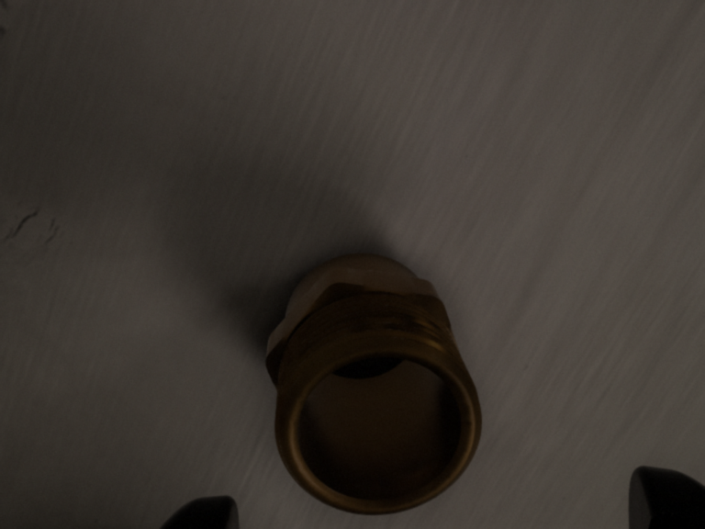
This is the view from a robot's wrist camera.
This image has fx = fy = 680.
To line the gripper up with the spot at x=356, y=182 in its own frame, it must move 13 millimeters up.
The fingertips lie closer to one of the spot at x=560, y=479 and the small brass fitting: the small brass fitting.
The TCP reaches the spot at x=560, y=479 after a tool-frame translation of 35 millimeters right, 40 millimeters down and 35 millimeters forward.
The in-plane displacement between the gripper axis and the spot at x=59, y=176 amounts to 44 millimeters left and 15 millimeters up.
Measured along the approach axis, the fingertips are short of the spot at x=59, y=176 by 47 millimeters.
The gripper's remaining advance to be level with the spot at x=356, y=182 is 46 millimeters.
